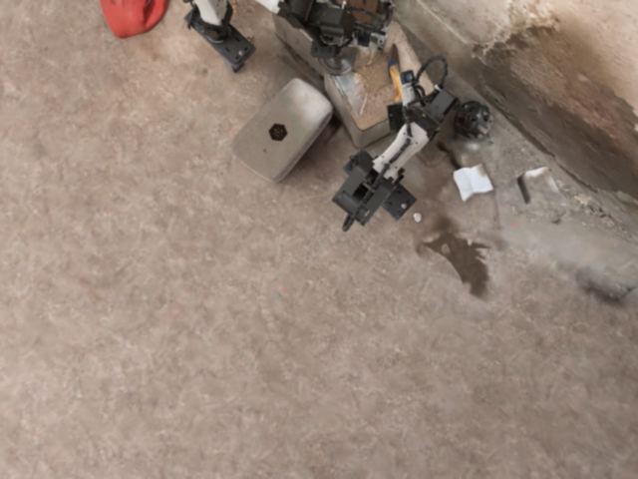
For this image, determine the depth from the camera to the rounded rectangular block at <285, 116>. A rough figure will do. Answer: 1.8m
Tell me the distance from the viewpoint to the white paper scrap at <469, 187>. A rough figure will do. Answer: 1.9m
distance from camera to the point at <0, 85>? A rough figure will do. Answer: 2.0m
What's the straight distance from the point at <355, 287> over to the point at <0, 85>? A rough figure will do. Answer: 1.3m
